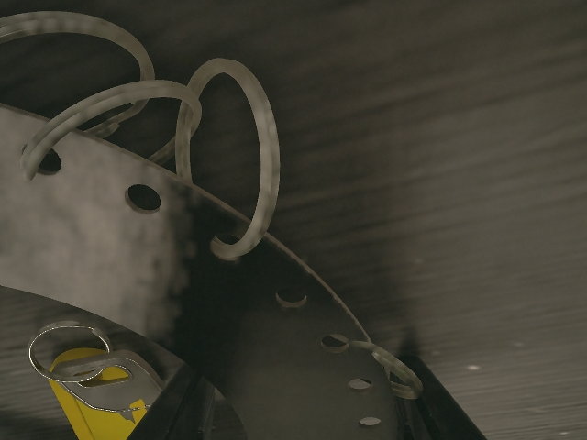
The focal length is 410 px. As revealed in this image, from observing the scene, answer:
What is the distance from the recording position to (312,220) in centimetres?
7.3

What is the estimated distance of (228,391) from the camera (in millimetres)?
70

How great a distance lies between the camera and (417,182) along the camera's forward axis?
68 millimetres

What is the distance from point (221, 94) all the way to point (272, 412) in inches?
2.13

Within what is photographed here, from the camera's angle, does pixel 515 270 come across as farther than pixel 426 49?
Yes

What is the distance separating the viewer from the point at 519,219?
7.2 centimetres

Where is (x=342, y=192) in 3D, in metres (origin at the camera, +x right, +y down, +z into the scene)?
(0.008, -0.005, 0.069)

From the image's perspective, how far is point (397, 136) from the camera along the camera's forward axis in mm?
63

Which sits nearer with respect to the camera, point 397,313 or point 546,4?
point 546,4

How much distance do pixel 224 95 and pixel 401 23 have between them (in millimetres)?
26

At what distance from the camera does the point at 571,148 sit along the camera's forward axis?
64 millimetres

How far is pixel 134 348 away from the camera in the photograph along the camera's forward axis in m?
0.10

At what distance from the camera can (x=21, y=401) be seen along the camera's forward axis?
0.11m

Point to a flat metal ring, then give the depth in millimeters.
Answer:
(165, 278), 55 millimeters

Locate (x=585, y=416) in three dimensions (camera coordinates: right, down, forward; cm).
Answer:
(7.7, 5.2, 10.8)

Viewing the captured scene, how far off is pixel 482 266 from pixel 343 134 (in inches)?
1.53

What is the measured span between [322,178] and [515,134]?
3.0 cm

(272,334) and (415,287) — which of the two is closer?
(272,334)
